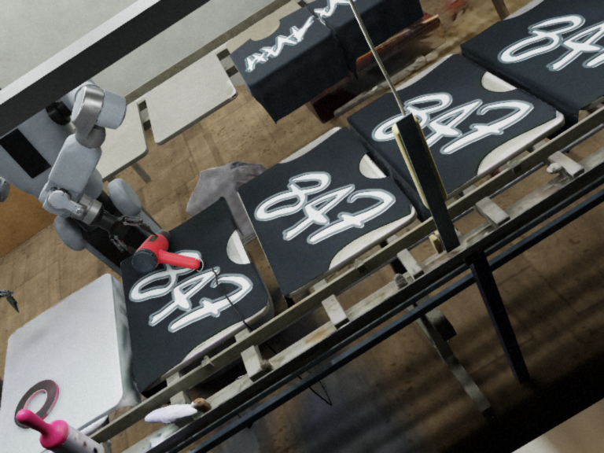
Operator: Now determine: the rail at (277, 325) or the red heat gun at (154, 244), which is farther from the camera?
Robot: The farther one is the red heat gun.
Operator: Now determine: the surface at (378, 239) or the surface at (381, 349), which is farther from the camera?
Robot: The farther one is the surface at (381, 349).
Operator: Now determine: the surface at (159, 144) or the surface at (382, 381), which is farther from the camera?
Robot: The farther one is the surface at (159, 144).
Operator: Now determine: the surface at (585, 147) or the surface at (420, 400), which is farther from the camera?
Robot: The farther one is the surface at (585, 147).
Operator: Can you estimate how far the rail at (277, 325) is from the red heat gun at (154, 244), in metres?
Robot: About 0.52 m apart.
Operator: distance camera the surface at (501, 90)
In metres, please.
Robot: It's roughly 1.66 m from the lens.
